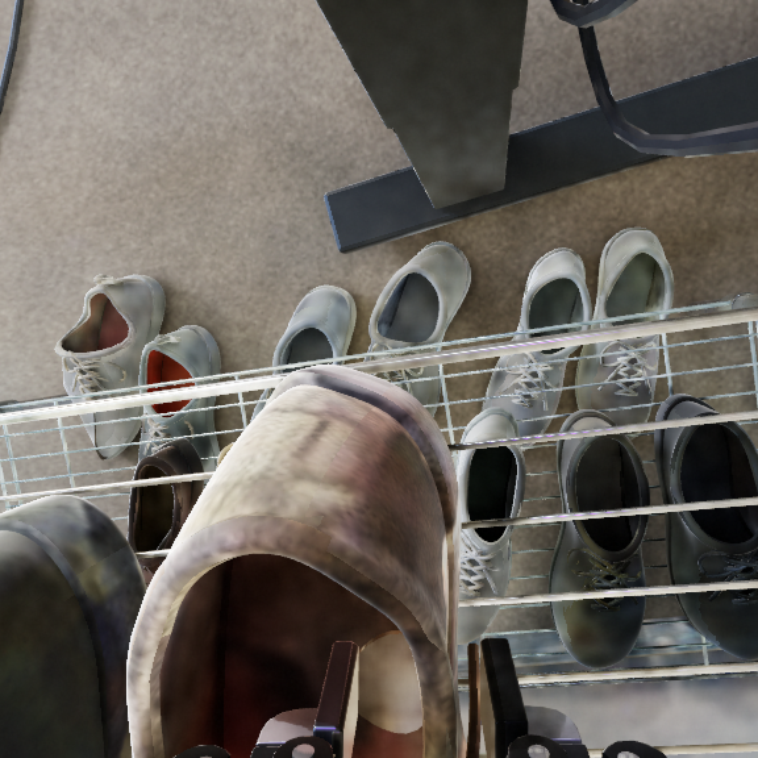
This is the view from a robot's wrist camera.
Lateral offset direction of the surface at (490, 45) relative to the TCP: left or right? right
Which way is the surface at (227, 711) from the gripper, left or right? left
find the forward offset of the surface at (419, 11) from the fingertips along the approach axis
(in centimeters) 13.0
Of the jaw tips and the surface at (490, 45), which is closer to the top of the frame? the surface at (490, 45)
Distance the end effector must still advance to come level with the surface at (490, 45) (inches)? 7.2
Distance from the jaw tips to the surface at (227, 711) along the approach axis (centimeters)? 3.1
